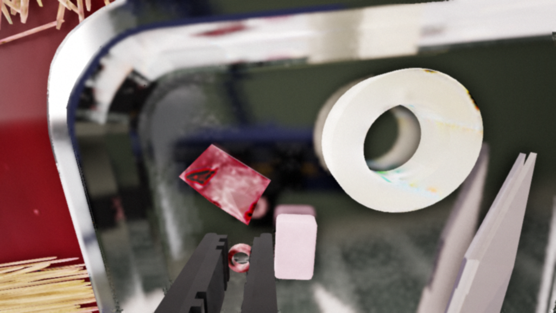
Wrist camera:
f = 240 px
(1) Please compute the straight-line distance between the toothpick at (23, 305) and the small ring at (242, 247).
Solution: 11.9 cm
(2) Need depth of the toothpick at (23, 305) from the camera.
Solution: 11.2 cm
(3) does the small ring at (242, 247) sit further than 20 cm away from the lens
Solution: No
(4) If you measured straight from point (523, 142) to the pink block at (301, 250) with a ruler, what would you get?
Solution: 9.6 cm
